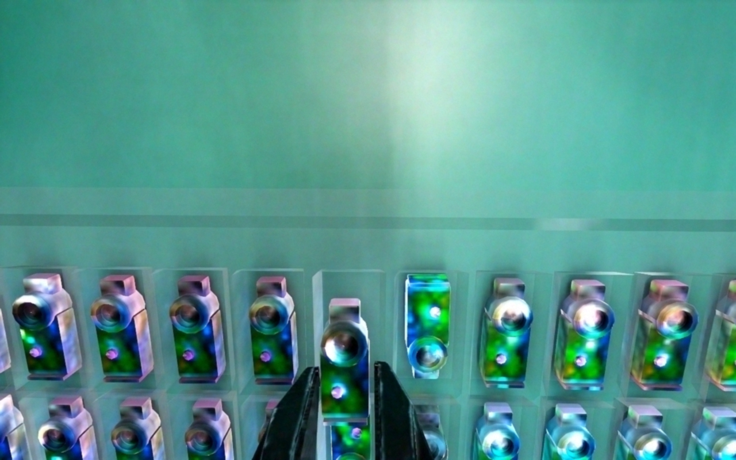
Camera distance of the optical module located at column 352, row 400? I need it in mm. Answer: Estimated at 103 millimeters.
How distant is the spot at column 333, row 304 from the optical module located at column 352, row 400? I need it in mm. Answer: Somewhere around 26 millimeters.
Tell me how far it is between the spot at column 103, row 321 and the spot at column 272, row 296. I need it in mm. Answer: Close to 52 millimeters.
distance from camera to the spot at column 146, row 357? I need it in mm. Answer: It's 124 millimeters away.
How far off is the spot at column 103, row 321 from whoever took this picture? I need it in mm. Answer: 118 millimeters, roughly.
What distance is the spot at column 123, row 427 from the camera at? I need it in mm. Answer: Approximately 124 millimeters.
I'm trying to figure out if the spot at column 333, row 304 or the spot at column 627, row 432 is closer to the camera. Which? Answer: I'd say the spot at column 333, row 304.
